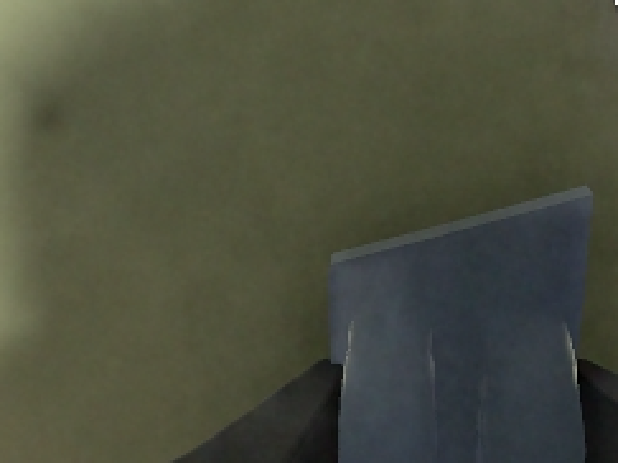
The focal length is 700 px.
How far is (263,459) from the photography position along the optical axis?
4.3 centimetres

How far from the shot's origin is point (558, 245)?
0.212ft

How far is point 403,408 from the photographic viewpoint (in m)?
0.062

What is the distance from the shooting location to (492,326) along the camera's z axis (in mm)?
66

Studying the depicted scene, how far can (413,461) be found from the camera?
6.1cm

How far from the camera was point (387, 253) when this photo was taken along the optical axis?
0.067 metres

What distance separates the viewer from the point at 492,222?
2.55 inches
